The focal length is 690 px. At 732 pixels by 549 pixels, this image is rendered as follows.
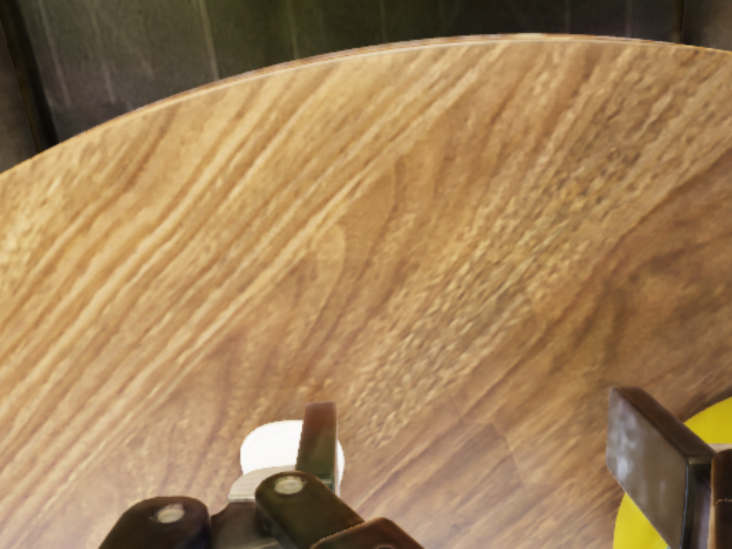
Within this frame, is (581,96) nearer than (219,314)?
Yes

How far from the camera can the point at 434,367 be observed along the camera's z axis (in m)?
0.25

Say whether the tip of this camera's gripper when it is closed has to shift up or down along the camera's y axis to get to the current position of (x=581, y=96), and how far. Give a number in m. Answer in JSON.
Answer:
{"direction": "up", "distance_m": 0.092}

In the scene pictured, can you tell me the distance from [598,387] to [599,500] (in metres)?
0.05

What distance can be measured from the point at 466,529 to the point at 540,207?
0.14 metres

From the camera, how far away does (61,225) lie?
0.742ft

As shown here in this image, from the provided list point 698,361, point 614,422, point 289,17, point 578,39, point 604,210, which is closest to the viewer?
point 614,422

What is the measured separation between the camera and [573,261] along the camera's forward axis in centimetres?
23.5

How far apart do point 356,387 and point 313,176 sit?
0.262 feet

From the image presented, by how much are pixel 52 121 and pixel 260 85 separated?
1162mm

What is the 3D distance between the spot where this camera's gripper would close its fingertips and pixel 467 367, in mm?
81

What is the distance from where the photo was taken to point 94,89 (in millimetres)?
1211

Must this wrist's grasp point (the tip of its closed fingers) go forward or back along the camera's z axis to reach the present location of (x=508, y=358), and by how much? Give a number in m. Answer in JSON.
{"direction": "forward", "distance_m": 0.079}

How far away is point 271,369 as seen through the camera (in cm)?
24.8

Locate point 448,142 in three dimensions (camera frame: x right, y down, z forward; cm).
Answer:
(2.6, -4.2, 21.9)

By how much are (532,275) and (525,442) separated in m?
0.07

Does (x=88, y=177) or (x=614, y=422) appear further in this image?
(x=88, y=177)

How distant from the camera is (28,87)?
3.954 ft

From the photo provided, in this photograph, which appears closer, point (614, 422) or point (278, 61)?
point (614, 422)

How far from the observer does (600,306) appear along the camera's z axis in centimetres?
24.2

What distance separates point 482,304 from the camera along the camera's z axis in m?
0.24

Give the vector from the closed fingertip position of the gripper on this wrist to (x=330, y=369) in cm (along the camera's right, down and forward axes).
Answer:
(-3.8, -0.2, 7.9)

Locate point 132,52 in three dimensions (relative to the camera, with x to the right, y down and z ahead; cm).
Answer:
(-40.1, -38.1, 119.1)

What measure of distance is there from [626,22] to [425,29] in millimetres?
357

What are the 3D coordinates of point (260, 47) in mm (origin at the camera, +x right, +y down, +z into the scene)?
(-183, -393, 1195)

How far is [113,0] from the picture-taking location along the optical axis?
116.0 centimetres

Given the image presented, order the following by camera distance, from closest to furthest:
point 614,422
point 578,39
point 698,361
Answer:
point 614,422, point 578,39, point 698,361
